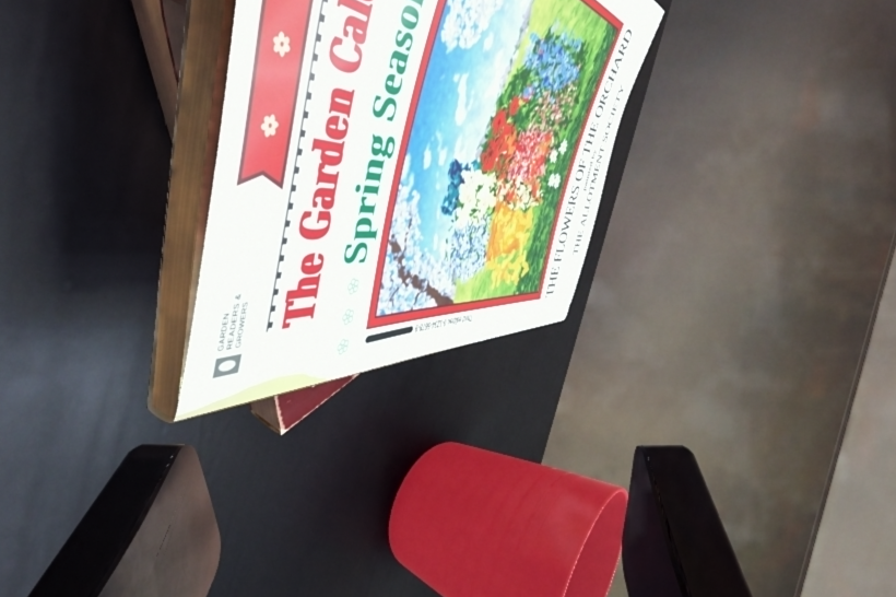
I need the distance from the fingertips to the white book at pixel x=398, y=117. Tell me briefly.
About 9.8 cm straight-line.

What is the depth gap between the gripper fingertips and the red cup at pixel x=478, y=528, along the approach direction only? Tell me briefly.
Roughly 11.4 cm.

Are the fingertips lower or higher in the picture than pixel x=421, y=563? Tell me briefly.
The fingertips are higher in the picture.

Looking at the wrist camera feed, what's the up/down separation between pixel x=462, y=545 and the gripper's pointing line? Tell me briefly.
Just 14.1 cm down.

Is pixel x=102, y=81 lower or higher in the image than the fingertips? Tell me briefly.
In the image, pixel x=102, y=81 appears higher than the fingertips.

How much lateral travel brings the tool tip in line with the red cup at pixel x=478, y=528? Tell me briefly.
Should be 0.7 cm right.

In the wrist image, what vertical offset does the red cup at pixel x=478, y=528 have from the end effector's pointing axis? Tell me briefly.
Estimate: 13.4 cm down.

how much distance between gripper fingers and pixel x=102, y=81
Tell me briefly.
11.0 cm, roughly.

